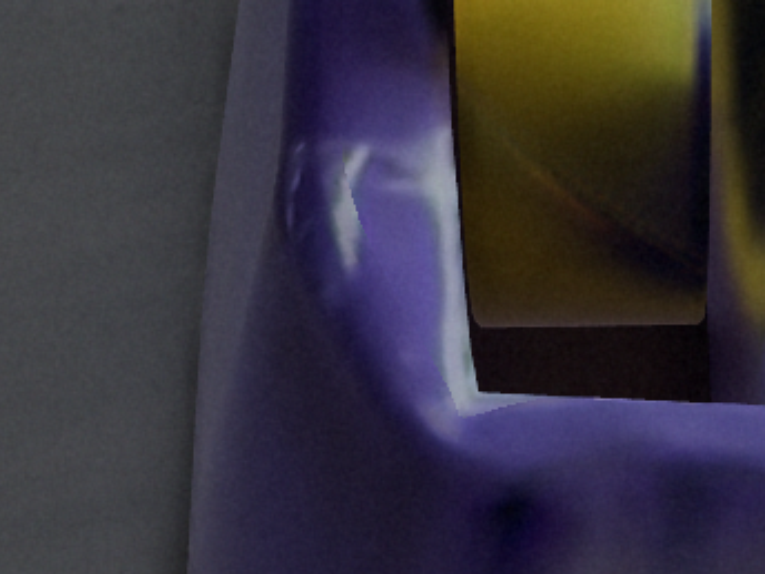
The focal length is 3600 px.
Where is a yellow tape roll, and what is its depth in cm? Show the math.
Pixel: (603, 76)
Opposite edges: (460, 163), (708, 163)
Apparent size = 708 − 460 = 248 px
Real size ≈ 2.3 cm
Distance from the camera = focal length × real size ÷ apparent size = 3600 × 2.3 ÷ 248 = 33.4 cm
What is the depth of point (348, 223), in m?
0.324
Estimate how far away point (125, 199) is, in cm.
44.8
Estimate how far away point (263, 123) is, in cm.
36.3
